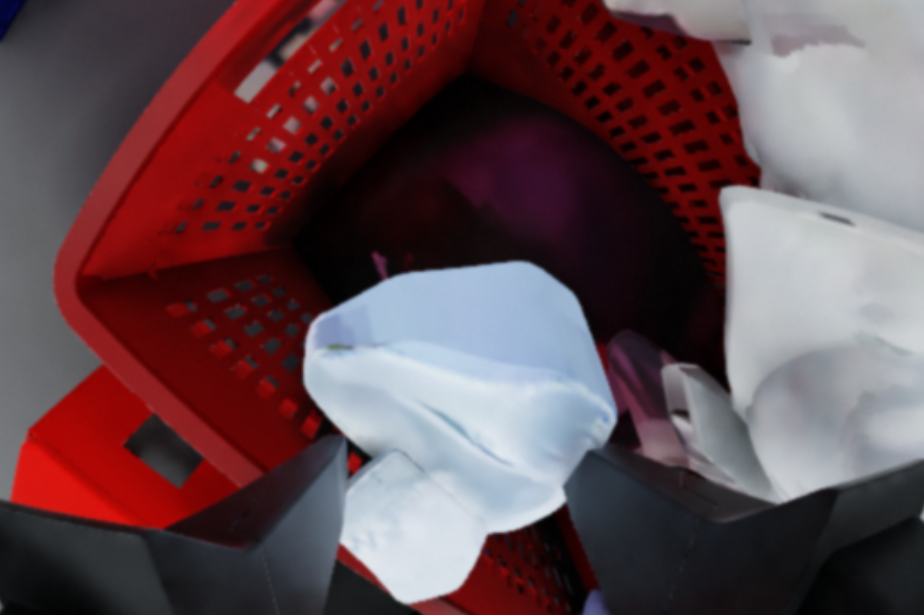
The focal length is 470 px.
The gap between the jaw tips and the red plastic basket seen at (425,190) is about 43.0 cm.
